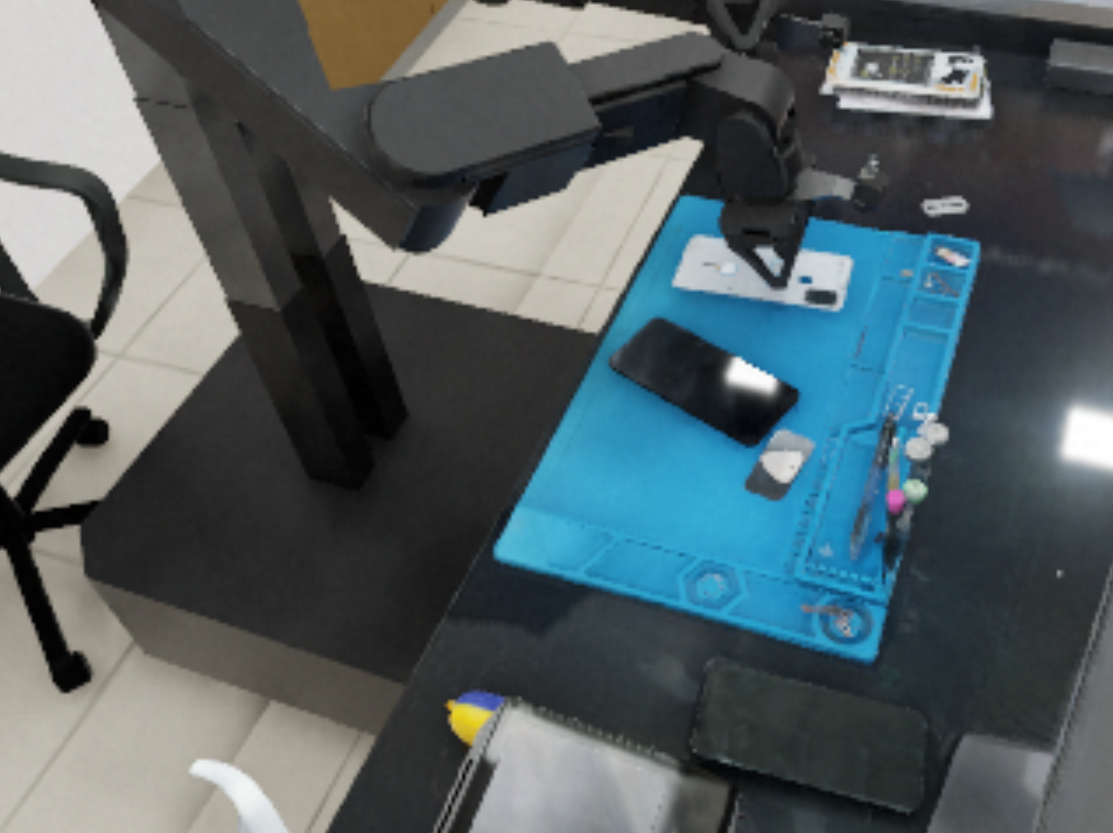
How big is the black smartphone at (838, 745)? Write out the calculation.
Actual size ≈ 15.3 cm
Edges: (700, 711), (923, 766)
Apparent size = √((923 − 700)² + (766 − 711)²) = 230 px
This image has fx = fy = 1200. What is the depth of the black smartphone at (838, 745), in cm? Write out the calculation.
Depth = focal length × actual size ÷ apparent size = 1200 × 15.3 ÷ 230 = 79.8 cm
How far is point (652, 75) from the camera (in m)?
0.93
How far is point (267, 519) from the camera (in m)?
1.62
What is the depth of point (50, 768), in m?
1.65
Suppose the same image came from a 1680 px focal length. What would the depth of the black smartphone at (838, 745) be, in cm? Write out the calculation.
Depth = focal length × actual size ÷ apparent size = 1680 × 15.3 ÷ 230 = 111.8 cm
